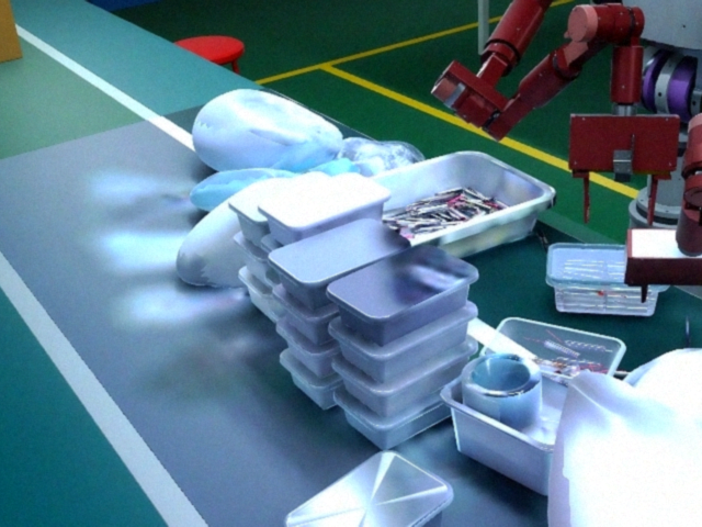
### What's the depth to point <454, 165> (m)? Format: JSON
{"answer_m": 1.86}

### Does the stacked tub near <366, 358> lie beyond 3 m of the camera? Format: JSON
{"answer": false}

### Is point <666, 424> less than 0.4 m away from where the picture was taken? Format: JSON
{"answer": false}

